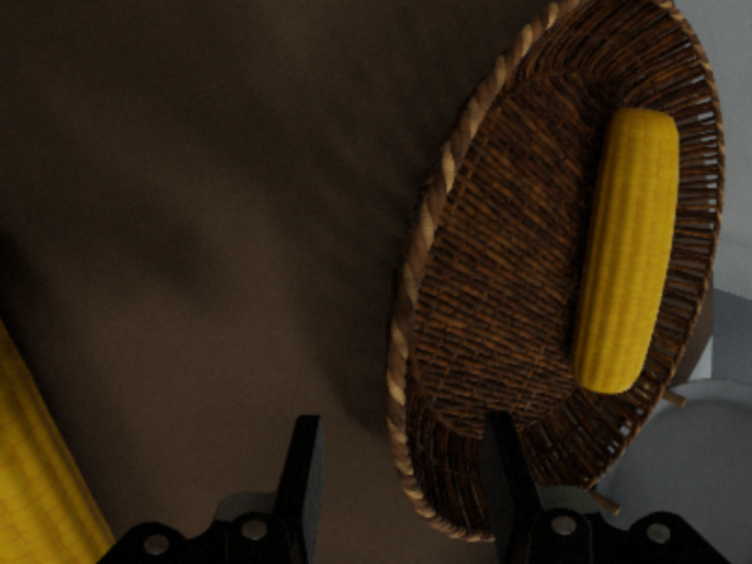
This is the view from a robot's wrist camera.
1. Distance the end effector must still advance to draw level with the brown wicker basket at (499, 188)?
98 mm
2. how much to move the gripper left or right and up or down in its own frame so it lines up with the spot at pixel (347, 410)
left 21 mm, down 38 mm
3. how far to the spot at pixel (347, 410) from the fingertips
76 mm
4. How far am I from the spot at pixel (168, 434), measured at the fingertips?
86 mm
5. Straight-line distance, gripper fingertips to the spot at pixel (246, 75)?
114 mm
